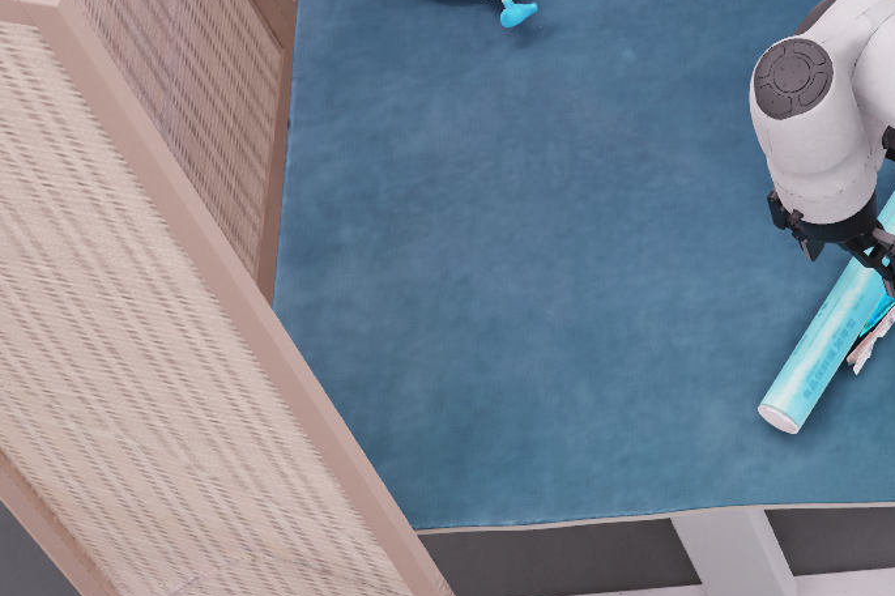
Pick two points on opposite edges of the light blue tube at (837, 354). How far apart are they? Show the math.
Actual span ≈ 5.9 cm
Edge pixels: (804, 333), (859, 368)
Span in pixels = √((859 − 804)² + (368 − 333)²) = 65 px
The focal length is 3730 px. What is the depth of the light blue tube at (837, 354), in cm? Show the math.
Distance = focal length × actual span ÷ span in pixels = 3730 × 5.9 ÷ 65 = 338.6 cm
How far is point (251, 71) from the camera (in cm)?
436.3
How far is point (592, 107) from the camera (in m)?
3.563
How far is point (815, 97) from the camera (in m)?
3.062
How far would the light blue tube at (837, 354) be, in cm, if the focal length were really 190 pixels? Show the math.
Distance = focal length × actual span ÷ span in pixels = 190 × 5.9 ÷ 65 = 17.2 cm
